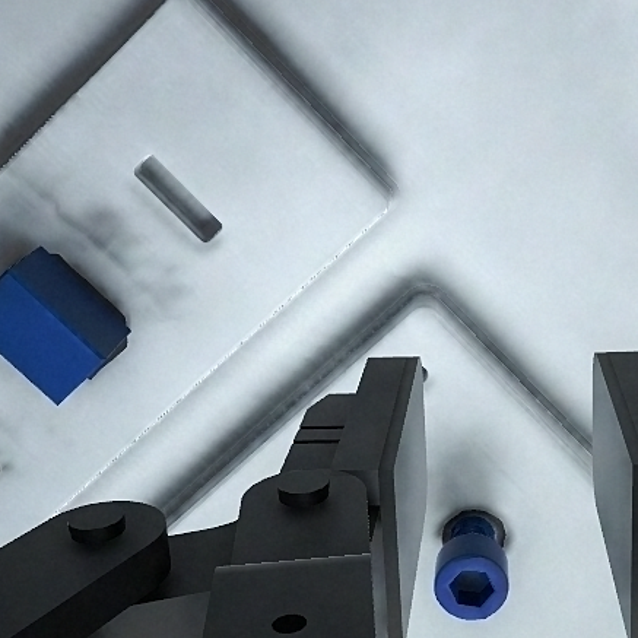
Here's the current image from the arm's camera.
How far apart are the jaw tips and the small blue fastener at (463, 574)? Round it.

About 6 centimetres.

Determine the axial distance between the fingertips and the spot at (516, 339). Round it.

About 6 centimetres along the axis.

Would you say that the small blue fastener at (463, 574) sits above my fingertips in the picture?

No.

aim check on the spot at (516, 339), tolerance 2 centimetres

yes

